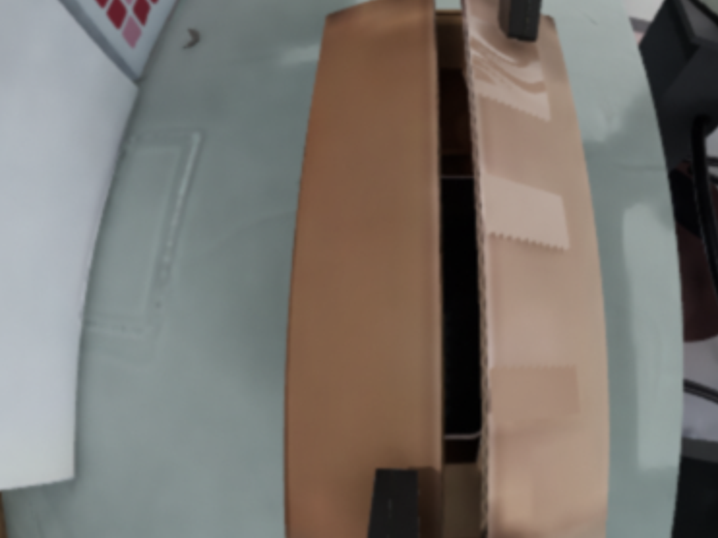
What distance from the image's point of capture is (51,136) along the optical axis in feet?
0.86

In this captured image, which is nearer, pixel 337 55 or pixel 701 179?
pixel 337 55

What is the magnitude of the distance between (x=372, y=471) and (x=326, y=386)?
0.03 meters

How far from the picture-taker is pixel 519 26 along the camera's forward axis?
13.0 cm

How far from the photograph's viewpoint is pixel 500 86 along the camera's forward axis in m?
0.14

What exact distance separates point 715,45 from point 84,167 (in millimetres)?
612

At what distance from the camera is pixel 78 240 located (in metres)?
0.30

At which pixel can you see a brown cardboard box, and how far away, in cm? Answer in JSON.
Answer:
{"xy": [508, 119], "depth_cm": 13.4}

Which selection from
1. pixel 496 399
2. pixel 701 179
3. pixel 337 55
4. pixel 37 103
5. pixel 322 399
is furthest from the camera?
pixel 701 179

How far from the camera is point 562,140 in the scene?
14.2cm

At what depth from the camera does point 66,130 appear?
0.28 m

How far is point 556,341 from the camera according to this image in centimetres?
11.9

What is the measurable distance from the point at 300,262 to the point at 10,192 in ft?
0.79

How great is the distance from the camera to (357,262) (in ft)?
0.45

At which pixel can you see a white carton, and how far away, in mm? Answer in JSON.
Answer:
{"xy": [10, 128], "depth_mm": 223}

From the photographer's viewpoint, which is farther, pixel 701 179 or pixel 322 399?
pixel 701 179

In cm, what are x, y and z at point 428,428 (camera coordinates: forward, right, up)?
(11.3, 1.8, -4.4)

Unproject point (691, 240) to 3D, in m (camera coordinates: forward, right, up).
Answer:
(0.738, 0.703, 0.065)

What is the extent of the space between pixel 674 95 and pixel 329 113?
1.869 feet
